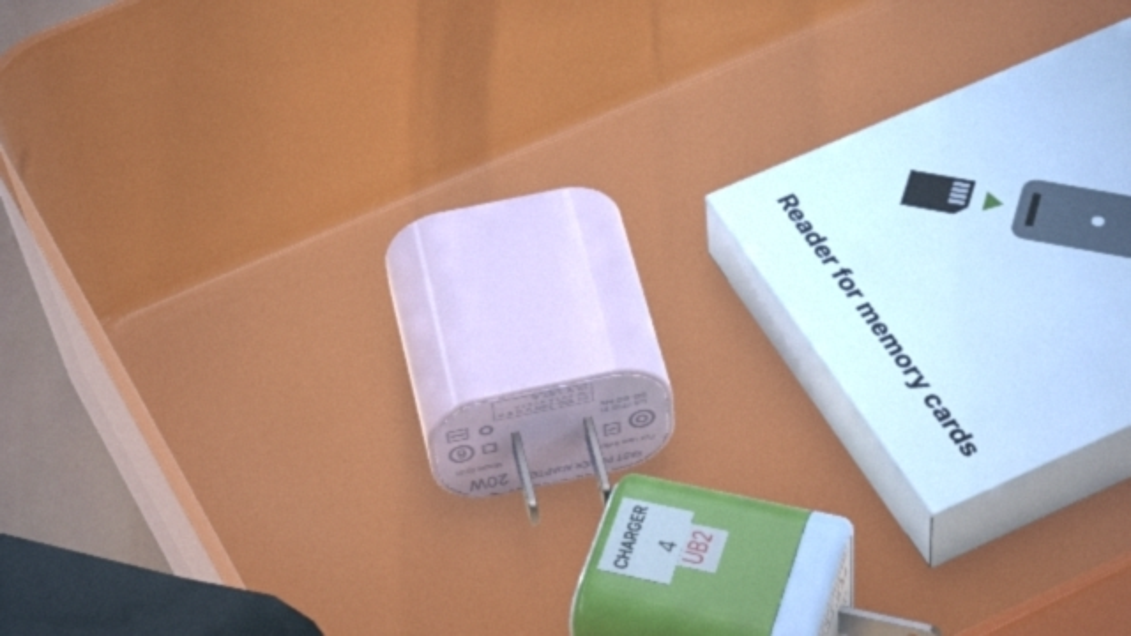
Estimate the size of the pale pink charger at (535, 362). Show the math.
Actual size ~ 5.1 cm
Endpoints: (498, 201), (563, 482)
Size in the image = sqrt((563 - 498)**2 + (482 - 201)**2) = 288 px
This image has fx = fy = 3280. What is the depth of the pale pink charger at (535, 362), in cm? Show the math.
Depth = focal length * actual size / size in the image = 3280 * 5.1 / 288 = 58.1 cm
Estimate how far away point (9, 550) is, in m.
0.258
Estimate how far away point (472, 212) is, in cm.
57.7
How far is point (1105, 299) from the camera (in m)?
0.571
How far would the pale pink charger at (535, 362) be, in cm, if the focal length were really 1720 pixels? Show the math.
Depth = focal length * actual size / size in the image = 1720 * 5.1 / 288 = 30.5 cm
